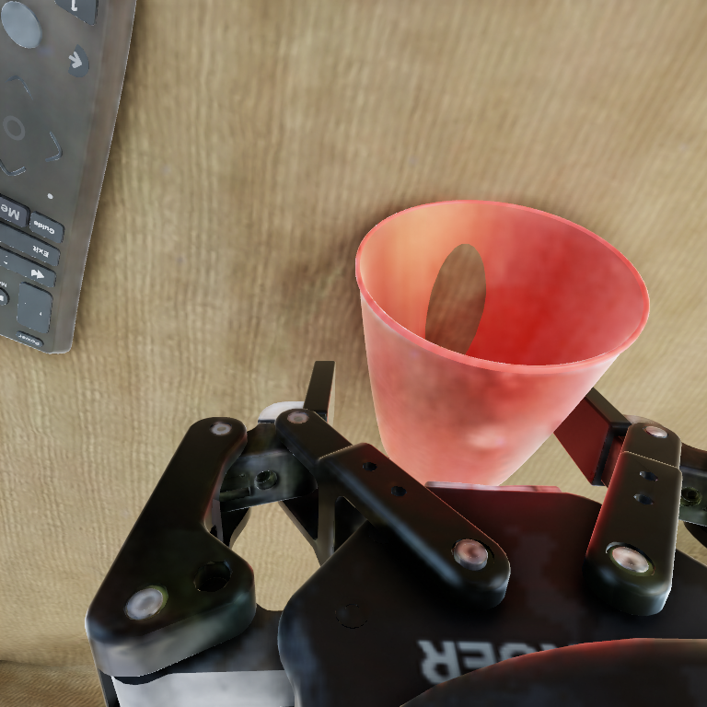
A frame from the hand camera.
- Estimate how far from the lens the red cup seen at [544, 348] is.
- 16.5 centimeters
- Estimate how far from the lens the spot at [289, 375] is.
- 19.8 centimeters
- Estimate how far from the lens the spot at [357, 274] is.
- 12.2 centimeters
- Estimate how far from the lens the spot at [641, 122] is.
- 14.3 centimeters
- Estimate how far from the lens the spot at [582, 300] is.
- 14.7 centimeters
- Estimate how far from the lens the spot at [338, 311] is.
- 18.0 centimeters
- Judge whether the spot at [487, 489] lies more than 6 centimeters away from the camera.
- yes
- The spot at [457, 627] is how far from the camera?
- 6.7 centimeters
